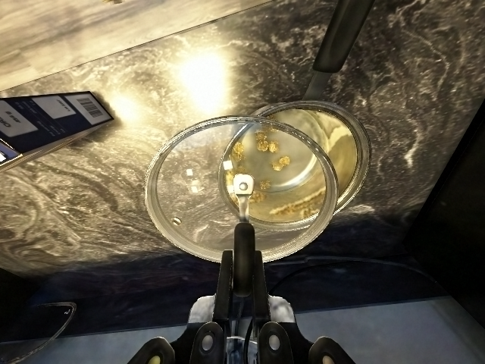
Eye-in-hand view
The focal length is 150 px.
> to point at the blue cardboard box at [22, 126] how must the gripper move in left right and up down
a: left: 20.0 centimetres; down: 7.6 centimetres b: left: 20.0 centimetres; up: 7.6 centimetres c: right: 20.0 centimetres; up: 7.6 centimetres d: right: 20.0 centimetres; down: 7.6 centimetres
b
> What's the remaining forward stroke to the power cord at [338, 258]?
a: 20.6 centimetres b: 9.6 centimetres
a
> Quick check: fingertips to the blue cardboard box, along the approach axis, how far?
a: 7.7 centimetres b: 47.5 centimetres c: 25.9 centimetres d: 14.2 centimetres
a
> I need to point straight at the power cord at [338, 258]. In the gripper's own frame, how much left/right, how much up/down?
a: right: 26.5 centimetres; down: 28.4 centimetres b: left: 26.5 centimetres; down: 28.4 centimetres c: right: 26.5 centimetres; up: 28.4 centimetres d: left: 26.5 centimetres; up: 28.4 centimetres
a
